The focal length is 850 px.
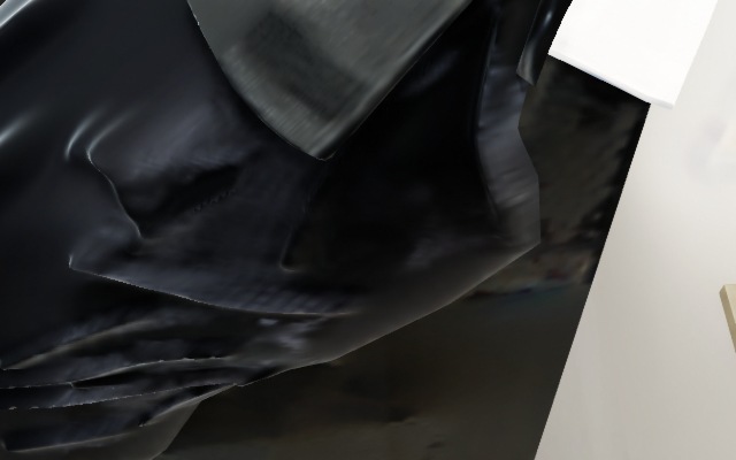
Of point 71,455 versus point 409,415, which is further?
point 409,415

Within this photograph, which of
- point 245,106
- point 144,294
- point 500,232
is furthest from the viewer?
point 500,232

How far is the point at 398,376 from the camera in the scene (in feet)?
1.569

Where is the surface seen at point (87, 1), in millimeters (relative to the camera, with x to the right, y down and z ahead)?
(-102, -83, 310)

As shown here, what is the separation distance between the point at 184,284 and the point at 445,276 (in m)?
0.111

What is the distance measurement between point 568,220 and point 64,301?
21.0 cm

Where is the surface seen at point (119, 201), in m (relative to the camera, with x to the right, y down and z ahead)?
(-0.078, -0.009, 0.267)

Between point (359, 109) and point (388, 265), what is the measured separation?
8.1cm

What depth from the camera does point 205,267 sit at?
11.69 inches

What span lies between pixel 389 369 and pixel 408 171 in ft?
0.677

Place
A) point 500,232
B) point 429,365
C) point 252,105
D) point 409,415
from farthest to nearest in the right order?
point 409,415
point 429,365
point 500,232
point 252,105

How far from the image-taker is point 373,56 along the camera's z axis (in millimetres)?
270

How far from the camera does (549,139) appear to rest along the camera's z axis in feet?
1.058

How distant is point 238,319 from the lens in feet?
1.097

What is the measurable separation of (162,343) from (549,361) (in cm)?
25.2

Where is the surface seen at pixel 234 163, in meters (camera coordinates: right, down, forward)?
(-0.042, -0.021, 0.270)

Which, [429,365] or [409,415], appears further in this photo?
[409,415]

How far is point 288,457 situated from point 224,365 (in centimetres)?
20.1

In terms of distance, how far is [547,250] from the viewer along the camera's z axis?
392 millimetres

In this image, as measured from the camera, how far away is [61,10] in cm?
30.2

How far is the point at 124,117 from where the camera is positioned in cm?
27.6

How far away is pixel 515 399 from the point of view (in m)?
0.543

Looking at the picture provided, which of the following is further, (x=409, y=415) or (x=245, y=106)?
(x=409, y=415)
